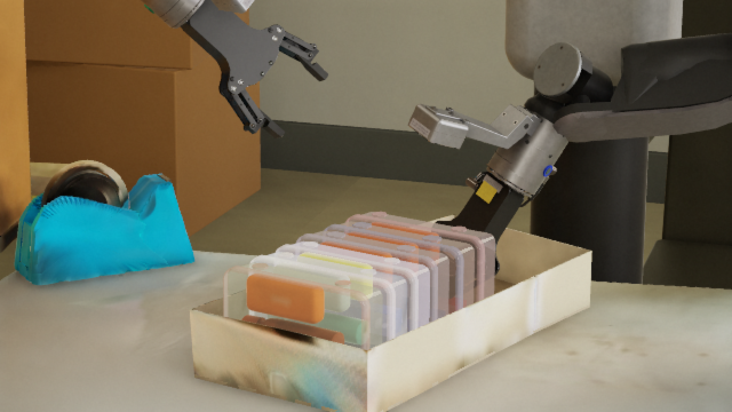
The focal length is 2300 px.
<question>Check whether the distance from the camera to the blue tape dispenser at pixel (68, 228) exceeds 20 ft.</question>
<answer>no</answer>
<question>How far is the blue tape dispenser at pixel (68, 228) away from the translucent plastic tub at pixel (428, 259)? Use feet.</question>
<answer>1.5</answer>
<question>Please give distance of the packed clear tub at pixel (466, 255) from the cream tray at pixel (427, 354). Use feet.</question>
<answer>0.4</answer>
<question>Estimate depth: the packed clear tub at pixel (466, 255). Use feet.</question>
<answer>7.4</answer>
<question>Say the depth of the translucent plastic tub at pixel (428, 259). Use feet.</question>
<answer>7.2</answer>
